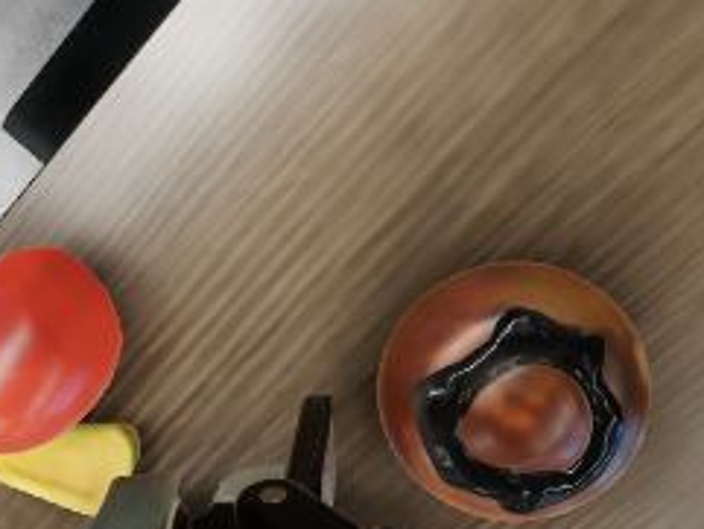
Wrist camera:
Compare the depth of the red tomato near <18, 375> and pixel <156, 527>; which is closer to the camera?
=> pixel <156, 527>
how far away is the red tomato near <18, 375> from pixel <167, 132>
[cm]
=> 6.4 cm
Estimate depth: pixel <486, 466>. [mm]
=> 156 mm
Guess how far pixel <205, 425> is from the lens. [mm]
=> 188 mm
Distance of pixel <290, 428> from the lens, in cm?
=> 18.7 cm
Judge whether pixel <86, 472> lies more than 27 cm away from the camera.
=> no
